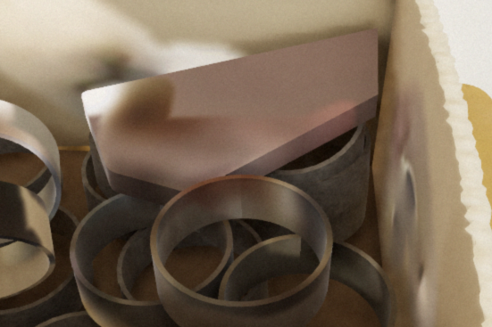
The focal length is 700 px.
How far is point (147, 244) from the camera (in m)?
0.413
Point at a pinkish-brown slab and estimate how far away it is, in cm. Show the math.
Location: (215, 116)
Edges: (99, 153), (377, 93)
Apparent span = sqrt((377 - 99)**2 + (153 - 93)**2) = 284 px
Actual span ~ 15.3 cm
Distance = focal length * actual span / apparent span = 700 * 15.3 / 284 = 37.7 cm
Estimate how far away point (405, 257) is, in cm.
36.1
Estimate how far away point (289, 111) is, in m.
0.377
